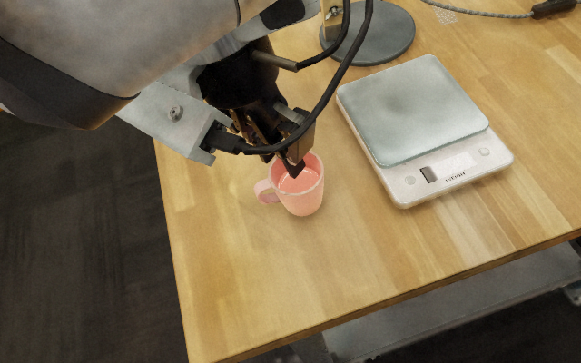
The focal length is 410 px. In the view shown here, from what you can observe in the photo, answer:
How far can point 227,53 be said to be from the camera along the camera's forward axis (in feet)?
0.973

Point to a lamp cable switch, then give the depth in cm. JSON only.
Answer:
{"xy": [540, 13], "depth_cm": 59.2}

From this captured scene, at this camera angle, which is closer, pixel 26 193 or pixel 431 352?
pixel 431 352

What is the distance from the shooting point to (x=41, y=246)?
1398mm

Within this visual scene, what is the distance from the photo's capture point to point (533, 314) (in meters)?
1.054

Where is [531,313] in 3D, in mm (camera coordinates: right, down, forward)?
(624, 342, 1056)

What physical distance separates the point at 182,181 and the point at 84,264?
0.983 metres

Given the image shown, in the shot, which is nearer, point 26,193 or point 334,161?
point 334,161

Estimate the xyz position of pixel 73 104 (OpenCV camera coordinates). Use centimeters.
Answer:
(-8.9, -3.2, 16.8)

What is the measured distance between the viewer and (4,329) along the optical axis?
4.127ft

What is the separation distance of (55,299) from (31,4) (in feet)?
4.580

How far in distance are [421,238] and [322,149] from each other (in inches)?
6.76

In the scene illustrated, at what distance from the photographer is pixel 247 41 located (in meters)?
0.295

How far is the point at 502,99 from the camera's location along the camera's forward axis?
1.773ft

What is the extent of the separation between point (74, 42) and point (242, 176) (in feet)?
1.288

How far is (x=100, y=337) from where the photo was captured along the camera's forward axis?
3.935 feet

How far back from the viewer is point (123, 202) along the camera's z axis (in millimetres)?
1441

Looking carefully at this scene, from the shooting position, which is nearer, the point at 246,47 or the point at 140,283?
the point at 246,47
